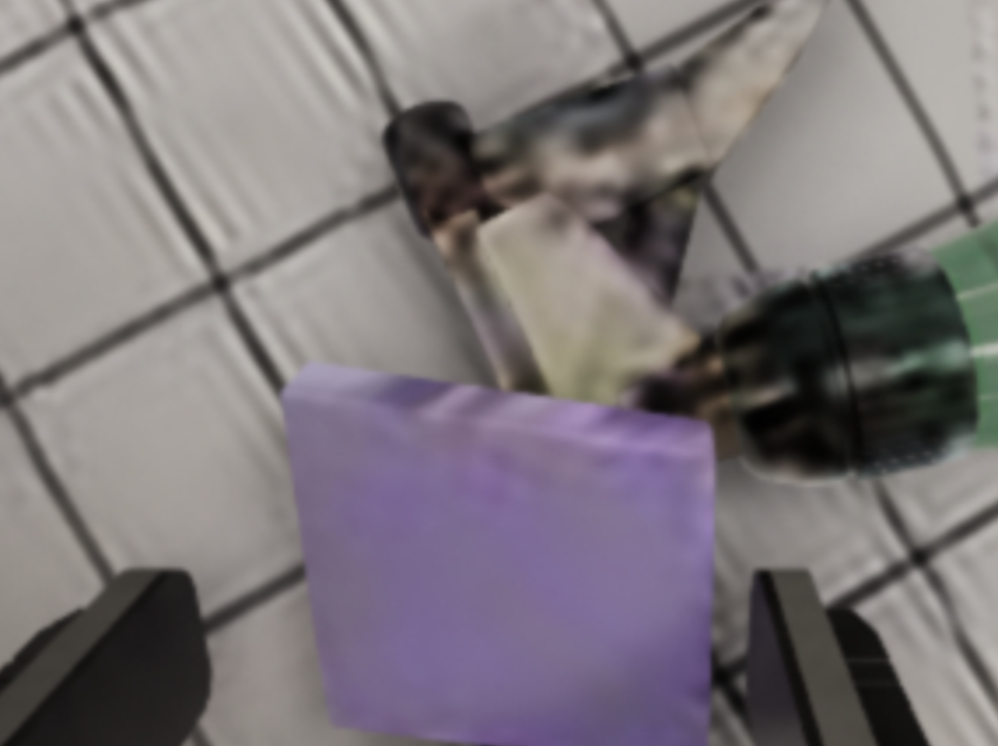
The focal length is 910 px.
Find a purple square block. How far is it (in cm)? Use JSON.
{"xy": [516, 555], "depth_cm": 12.3}
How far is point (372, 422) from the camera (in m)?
0.115
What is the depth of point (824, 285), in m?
0.126
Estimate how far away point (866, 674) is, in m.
0.102
